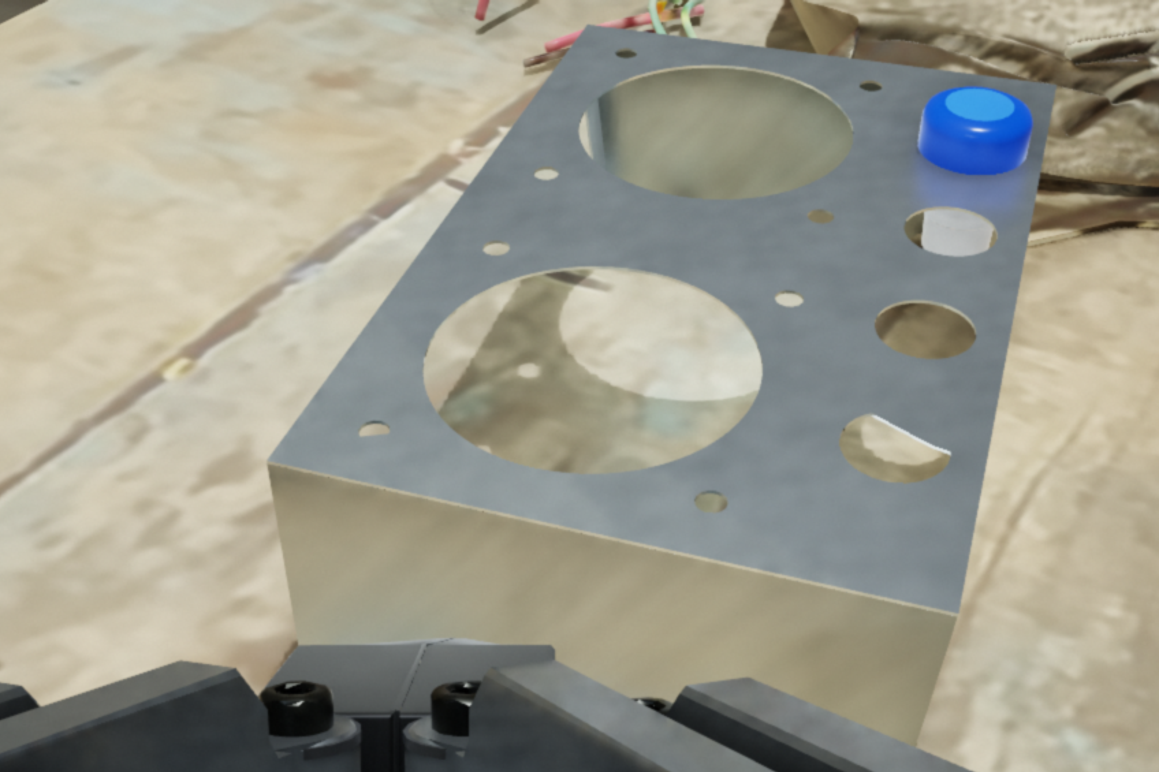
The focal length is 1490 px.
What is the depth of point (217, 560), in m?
0.361
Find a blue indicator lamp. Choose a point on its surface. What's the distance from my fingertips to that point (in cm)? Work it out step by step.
Where the fingertips would meet: pixel (452, 648), depth ≈ 18.0 cm
Blue indicator lamp: pixel (947, 142), depth ≈ 36.9 cm
Forward = object depth - fingertip depth = 36.9 - 18.0 = 18.9 cm
Right of the fingertips ≈ 10.9 cm
Down from the fingertips ≈ -9.8 cm
Straight-line distance = √(forward² + right² + down²) = √(18.9² + 10.9² + (-9.8)²) = 23.9 cm
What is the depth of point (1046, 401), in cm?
40.1
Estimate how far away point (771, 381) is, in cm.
31.0
